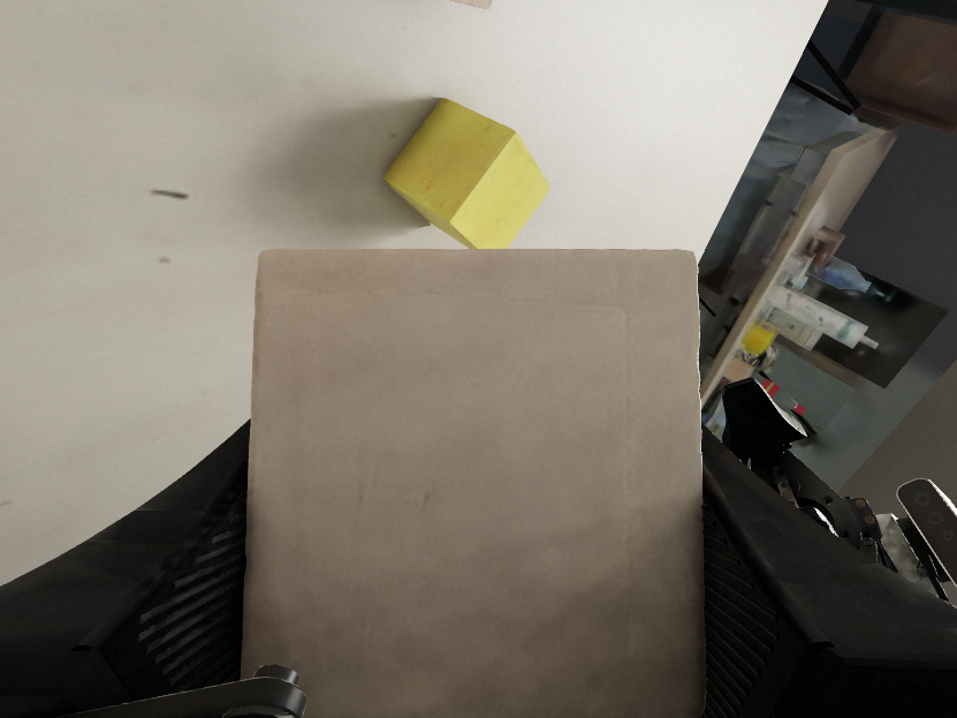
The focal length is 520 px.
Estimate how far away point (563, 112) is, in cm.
39.5
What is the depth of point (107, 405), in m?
0.256
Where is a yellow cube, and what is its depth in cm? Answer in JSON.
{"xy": [479, 184], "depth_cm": 27.5}
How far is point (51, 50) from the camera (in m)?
0.177
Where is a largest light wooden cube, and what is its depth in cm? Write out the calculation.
Location: (548, 387)
Endpoints: (247, 484), (702, 484)
Size in pixels = 702 - 247 = 455 px
Actual size ≈ 7.9 cm
Depth = focal length × actual size / size in pixels = 520 × 7.9 / 455 = 9.0 cm
